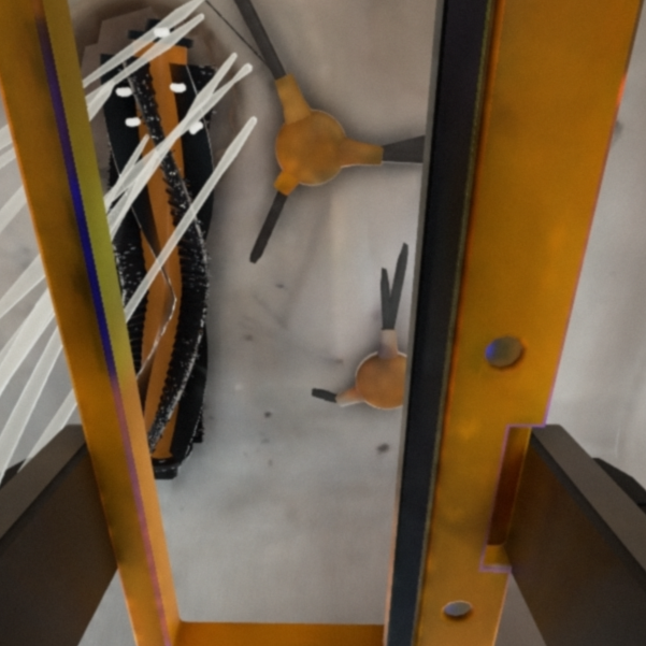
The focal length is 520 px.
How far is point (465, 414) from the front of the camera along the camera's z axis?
66mm

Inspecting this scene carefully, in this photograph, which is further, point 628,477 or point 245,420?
point 245,420

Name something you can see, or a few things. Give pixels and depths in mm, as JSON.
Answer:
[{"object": "side brush", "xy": [318, 161], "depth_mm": 190}]

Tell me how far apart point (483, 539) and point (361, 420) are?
0.17 meters

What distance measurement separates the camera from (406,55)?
0.18 m

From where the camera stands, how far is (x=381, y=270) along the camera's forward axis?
0.22m

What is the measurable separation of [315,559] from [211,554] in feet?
0.16

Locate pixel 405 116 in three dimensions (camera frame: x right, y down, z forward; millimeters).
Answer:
(30, -74, 188)

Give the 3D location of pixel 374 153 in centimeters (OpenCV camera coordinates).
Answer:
(1.9, -6.1, 18.8)

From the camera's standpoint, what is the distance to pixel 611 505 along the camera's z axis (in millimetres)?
58

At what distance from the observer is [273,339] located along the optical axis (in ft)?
0.77

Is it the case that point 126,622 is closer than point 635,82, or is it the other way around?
point 635,82

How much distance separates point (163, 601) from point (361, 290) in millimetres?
155

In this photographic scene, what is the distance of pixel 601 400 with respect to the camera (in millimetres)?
231

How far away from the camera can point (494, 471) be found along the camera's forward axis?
0.228 ft

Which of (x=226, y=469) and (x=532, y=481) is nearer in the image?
(x=532, y=481)

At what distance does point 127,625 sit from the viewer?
0.707 ft
